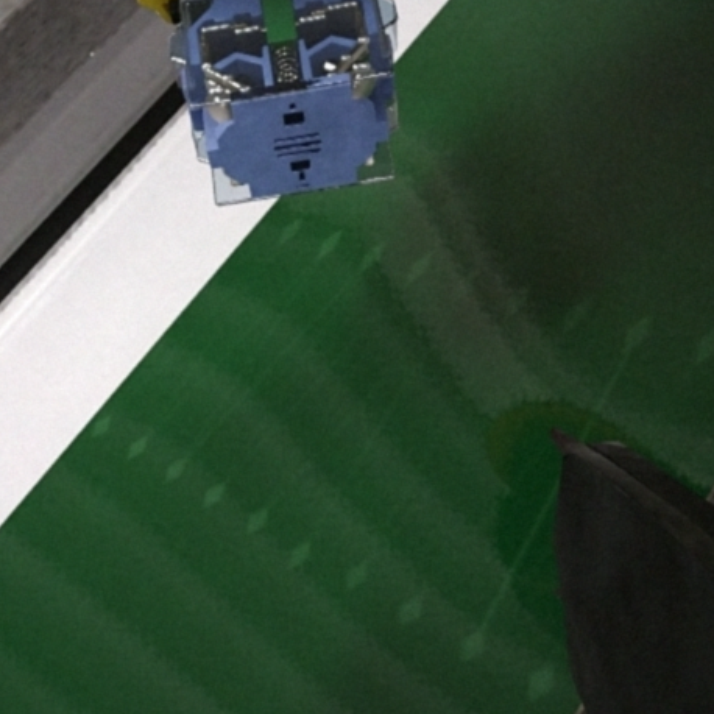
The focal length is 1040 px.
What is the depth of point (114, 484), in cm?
25.3
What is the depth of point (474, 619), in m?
0.188
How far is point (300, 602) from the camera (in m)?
0.208
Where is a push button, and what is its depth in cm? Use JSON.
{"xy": [326, 83], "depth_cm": 15.3}
